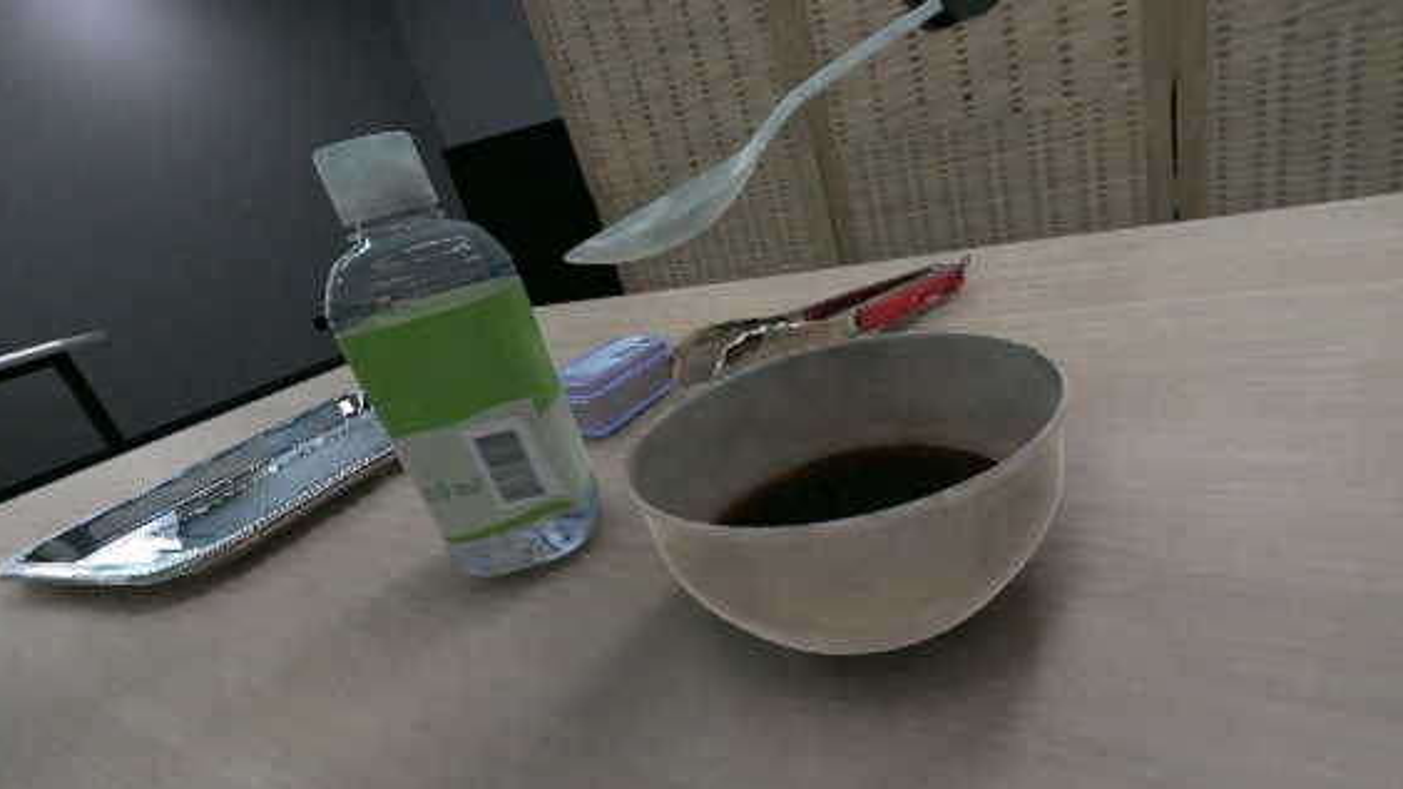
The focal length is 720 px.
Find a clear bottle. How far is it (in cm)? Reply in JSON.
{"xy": [406, 347], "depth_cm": 23.2}
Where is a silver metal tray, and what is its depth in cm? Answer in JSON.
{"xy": [324, 449], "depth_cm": 50.7}
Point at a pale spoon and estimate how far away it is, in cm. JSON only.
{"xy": [690, 220], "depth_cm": 15.8}
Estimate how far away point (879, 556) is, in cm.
14.7
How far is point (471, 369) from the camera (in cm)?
23.9
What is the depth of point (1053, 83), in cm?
93.8
